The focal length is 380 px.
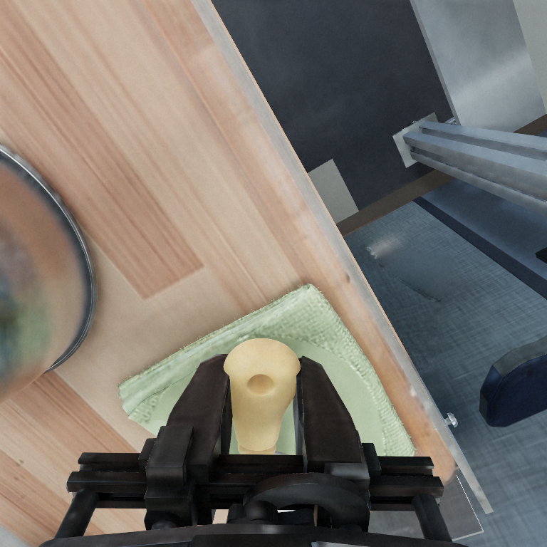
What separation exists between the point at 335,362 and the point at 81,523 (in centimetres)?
10.3

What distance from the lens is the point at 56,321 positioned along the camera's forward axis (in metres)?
0.135

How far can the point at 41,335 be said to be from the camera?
0.130 m

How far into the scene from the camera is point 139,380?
0.169 metres

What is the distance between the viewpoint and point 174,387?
0.166 metres

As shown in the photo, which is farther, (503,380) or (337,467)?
(503,380)

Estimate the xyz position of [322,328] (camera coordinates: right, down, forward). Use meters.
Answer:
(0.020, 0.022, 0.151)

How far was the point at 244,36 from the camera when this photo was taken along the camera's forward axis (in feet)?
1.850

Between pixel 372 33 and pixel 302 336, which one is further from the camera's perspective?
pixel 372 33

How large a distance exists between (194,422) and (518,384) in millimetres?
146

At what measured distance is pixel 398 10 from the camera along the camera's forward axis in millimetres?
548

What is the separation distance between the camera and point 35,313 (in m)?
0.124

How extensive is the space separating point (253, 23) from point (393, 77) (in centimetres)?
22.7

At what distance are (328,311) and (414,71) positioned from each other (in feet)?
1.893

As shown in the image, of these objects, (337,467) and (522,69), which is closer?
(337,467)

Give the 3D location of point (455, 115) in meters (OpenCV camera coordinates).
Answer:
(0.212, -0.184, 0.438)

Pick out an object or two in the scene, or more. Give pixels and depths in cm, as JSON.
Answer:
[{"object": "toy knife", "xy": [248, 369], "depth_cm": 12.4}]

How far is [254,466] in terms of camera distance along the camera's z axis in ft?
0.344
